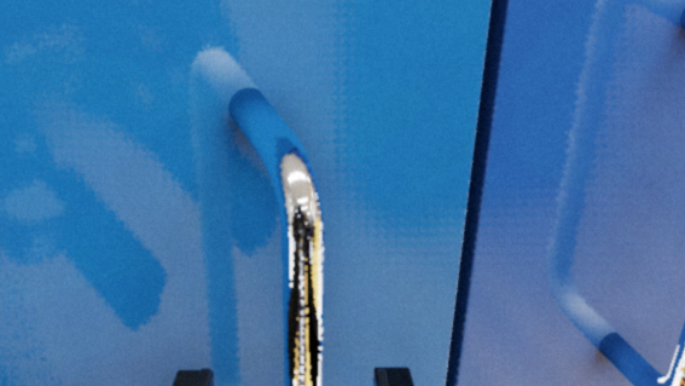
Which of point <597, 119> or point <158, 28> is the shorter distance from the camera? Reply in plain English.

Of point <597, 119> and point <158, 28>, the one in front from the camera's view is point <158, 28>.

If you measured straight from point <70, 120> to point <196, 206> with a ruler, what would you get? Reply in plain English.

Point <70, 120> and point <196, 206> sit about 3.2 cm from each other.

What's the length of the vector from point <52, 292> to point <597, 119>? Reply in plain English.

The direct distance between point <52, 292> and point <597, 119> works out to 12.7 cm.

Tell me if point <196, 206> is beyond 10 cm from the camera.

yes

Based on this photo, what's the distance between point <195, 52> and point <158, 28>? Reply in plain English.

The direct distance between point <195, 52> and point <158, 28> works out to 0.8 cm.

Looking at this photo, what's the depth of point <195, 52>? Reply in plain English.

Relative to the camera, point <195, 52> sits at a depth of 15.4 cm.

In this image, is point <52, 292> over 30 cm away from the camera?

no

